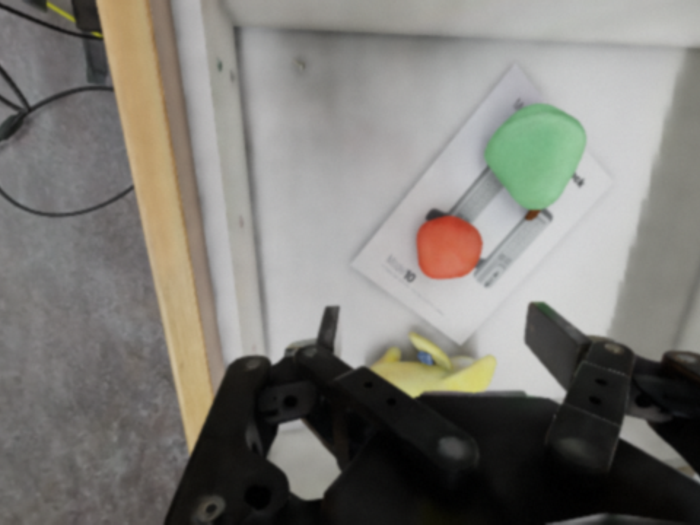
At what distance from the camera does the green toy at (x=540, y=130) appear? Use cm.
roughly 23.4 cm
Find the depth of the orange-red toy at (x=439, y=253). Use cm.
roughly 26.4 cm
Which is nearest the camera out of the spot at pixel (x=168, y=79) and the spot at pixel (x=199, y=302)?
the spot at pixel (x=168, y=79)
depth from camera for the spot at pixel (x=127, y=295)
Use cm.
roughly 100.8 cm
Are the camera and the spot at pixel (x=658, y=479) separated by more than 3 cm? Write 1 for yes and 0 for no.
1
Has the spot at pixel (x=181, y=255) got more than 30 cm of space between it and the camera? Write 1 for yes and 0 for no.
0
i need the depth for the spot at pixel (x=525, y=282)
Use cm.
roughly 34.3 cm
